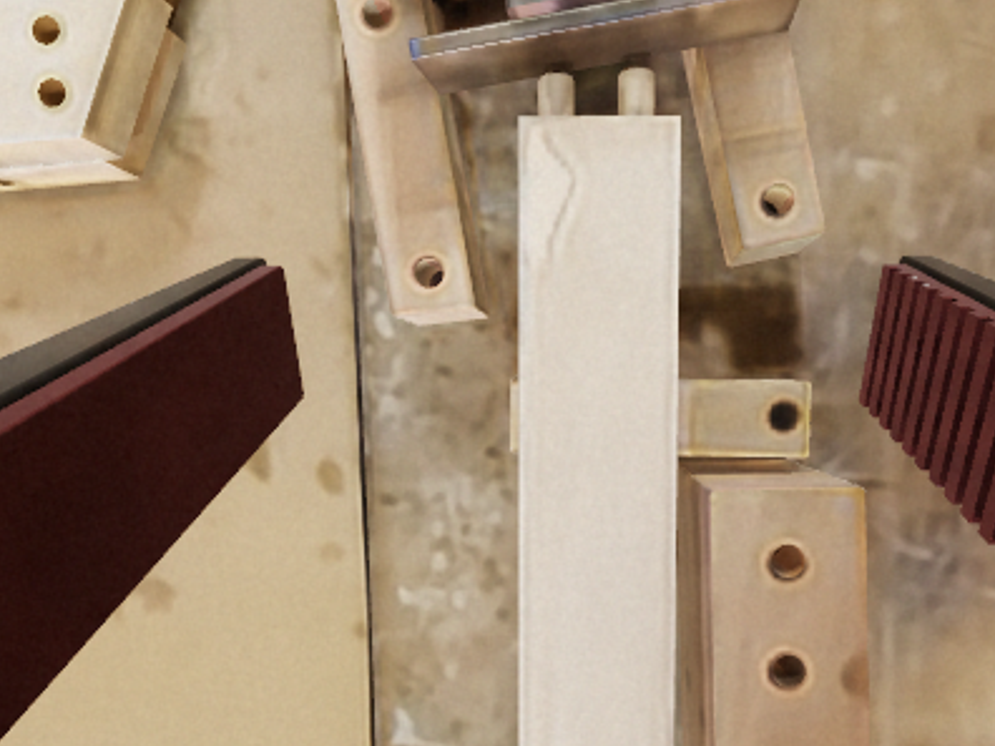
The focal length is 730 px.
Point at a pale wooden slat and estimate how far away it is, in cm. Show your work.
Position in the image: (606, 448)
Endpoints: (520, 433), (678, 433)
Apparent size = 678 - 520 = 158 px
True size ≈ 4.3 cm
Distance from the camera = focal length × true size / apparent size = 730 × 4.3 / 158 = 19.9 cm
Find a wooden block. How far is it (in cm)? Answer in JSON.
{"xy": [744, 149], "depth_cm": 21.5}
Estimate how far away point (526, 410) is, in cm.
19.8
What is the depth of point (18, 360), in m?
0.067
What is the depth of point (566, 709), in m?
0.202
